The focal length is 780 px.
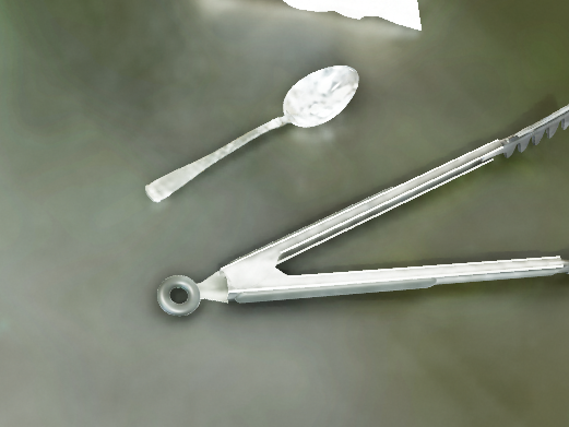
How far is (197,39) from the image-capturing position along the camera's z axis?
0.53m

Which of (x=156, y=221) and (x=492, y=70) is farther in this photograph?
(x=492, y=70)

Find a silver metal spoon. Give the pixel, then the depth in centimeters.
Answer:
[322, 87], 52.5 centimeters

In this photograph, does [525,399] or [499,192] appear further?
[499,192]

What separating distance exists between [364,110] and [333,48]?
0.180 feet

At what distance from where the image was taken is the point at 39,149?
1.504 feet

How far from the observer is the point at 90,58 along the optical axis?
49.7 cm

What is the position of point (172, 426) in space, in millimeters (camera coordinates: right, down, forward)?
(-57, 109, 403)

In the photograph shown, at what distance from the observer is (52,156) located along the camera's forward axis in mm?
458

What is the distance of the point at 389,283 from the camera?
1.487 ft

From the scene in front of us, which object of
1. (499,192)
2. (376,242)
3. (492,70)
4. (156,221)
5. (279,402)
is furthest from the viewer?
(492,70)

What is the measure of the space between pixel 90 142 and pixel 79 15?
9.7cm

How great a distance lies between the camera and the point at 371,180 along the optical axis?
50.9 cm

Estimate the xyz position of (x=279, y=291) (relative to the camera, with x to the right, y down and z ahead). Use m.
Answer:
(-0.003, 0.043, 0.437)

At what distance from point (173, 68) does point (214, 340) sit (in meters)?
0.18

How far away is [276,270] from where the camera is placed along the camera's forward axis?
17.34 inches

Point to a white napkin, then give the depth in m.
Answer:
(393, 3), 0.586 m

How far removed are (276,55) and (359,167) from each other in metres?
0.10

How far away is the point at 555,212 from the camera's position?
21.14 inches
